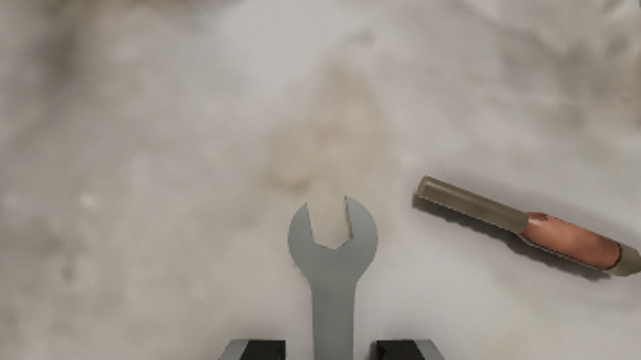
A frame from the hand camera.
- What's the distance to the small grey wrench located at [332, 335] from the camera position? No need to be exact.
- Approximately 8 centimeters.
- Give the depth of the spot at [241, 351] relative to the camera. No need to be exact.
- Approximately 7 centimeters.
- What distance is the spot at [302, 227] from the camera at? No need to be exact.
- Approximately 8 centimeters.
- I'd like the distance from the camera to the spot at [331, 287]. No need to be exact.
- Approximately 8 centimeters.
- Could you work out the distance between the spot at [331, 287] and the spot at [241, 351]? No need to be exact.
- Approximately 3 centimeters.
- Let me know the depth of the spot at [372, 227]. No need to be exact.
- Approximately 8 centimeters.
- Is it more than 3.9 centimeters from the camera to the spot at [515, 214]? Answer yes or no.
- Yes.
